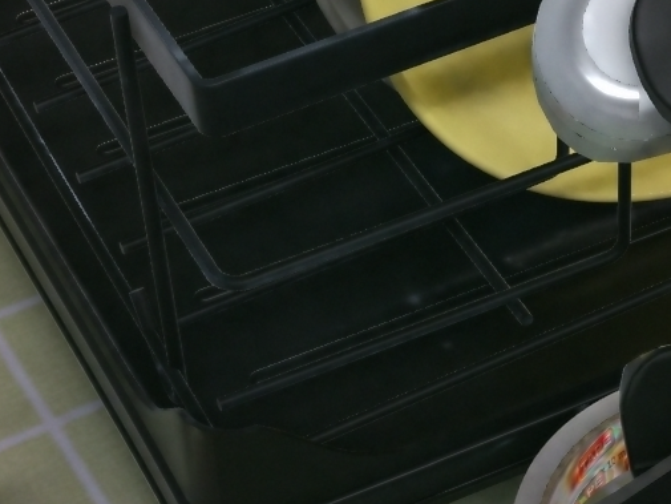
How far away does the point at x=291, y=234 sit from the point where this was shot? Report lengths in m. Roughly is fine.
0.63 meters.

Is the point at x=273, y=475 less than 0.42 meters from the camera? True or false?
False.

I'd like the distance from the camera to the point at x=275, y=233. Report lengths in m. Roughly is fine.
0.63 meters.

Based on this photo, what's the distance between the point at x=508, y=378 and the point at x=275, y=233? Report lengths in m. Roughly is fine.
0.07 meters.

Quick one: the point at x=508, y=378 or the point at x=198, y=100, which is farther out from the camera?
The point at x=508, y=378.

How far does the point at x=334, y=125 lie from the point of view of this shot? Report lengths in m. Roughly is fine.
0.66 meters.

